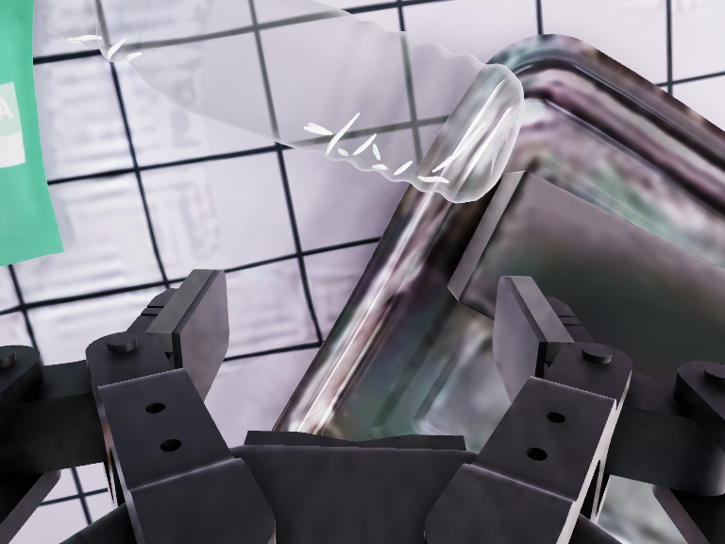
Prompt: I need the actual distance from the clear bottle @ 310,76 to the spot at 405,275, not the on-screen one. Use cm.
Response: Approx. 8.7cm.

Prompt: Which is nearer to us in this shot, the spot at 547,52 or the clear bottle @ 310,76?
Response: The clear bottle @ 310,76.

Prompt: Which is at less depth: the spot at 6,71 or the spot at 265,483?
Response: The spot at 265,483.

